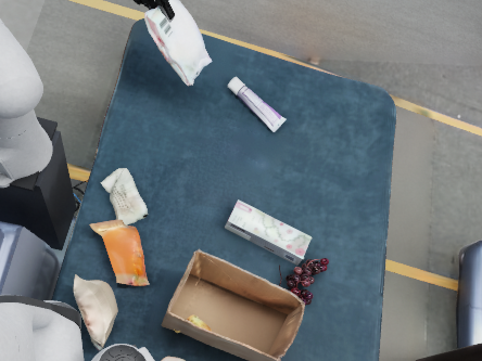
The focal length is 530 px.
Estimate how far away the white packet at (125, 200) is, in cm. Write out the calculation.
True size: about 11.5 cm
Endpoints: (112, 173), (135, 221)
Size in pixels = sqrt((135 - 112)^2 + (221 - 173)^2) = 53 px
Distance = focal length * true size / size in pixels = 530 * 11.5 / 53 = 115.0 cm
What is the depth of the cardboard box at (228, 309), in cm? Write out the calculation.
True size: about 25.6 cm
Endpoints: (177, 286), (294, 339)
Size in pixels = sqrt((294 - 177)^2 + (339 - 286)^2) = 128 px
Distance = focal length * true size / size in pixels = 530 * 25.6 / 128 = 106.0 cm
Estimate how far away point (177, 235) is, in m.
1.169
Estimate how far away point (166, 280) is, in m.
1.131
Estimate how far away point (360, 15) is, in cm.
256.4
